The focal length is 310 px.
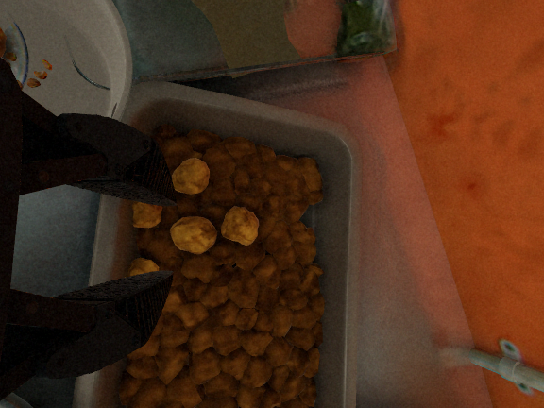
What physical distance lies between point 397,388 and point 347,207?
21.0 cm

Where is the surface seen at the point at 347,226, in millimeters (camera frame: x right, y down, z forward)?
(67, 20, 270)

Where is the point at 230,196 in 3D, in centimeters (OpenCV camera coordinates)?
(-3.4, -0.6, 26.5)

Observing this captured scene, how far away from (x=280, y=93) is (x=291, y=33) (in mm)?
67

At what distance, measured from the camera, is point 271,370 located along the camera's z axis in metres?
0.265

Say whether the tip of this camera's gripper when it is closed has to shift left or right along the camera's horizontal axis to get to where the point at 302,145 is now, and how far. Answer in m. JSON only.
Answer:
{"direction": "right", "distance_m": 0.094}

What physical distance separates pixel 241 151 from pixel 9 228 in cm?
21.2

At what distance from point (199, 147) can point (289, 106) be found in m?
0.106

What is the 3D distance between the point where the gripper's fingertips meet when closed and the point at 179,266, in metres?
0.061

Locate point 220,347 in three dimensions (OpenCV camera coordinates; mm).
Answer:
(-41, 116, 253)

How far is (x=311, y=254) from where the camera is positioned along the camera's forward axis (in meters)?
0.284

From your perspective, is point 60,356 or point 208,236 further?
point 208,236

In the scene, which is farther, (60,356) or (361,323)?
(361,323)

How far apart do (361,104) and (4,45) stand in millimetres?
300

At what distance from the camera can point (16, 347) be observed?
0.311ft

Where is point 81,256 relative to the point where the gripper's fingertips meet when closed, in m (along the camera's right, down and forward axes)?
(-0.082, 0.019, 0.051)

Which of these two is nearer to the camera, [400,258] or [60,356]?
[60,356]

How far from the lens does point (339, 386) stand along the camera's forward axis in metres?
0.256

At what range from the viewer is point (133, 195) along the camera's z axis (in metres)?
0.160

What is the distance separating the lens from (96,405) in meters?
0.205

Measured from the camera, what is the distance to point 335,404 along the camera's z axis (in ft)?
0.844

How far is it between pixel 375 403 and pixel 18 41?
428 millimetres

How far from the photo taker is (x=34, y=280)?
0.239 m

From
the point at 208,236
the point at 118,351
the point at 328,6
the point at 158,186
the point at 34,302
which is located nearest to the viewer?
the point at 34,302

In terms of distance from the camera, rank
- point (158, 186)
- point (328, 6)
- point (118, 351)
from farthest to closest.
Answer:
point (328, 6), point (158, 186), point (118, 351)

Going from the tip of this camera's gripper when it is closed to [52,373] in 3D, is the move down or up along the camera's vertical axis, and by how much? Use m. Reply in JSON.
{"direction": "down", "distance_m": 0.029}

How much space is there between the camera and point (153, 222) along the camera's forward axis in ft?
0.787
